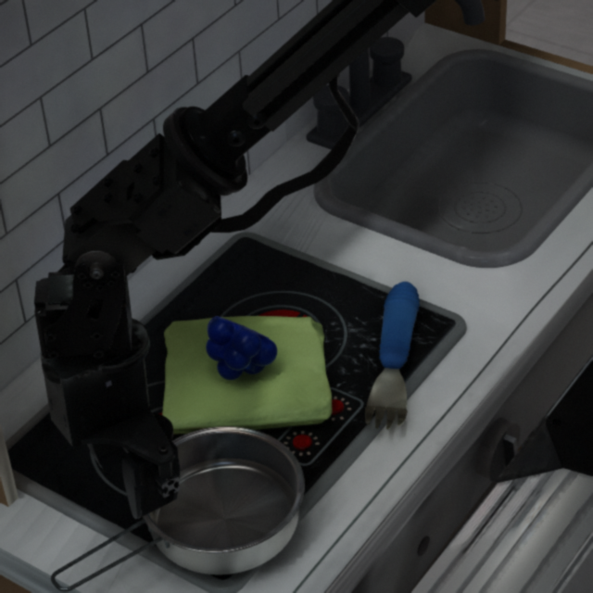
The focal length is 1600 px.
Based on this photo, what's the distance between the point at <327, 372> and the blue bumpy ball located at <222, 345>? 76mm
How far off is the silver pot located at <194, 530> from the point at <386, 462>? 128mm
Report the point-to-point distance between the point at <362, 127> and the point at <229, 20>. 179mm
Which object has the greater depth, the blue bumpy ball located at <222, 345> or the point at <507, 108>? The point at <507, 108>
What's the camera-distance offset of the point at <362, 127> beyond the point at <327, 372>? 214mm
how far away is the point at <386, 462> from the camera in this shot 983mm
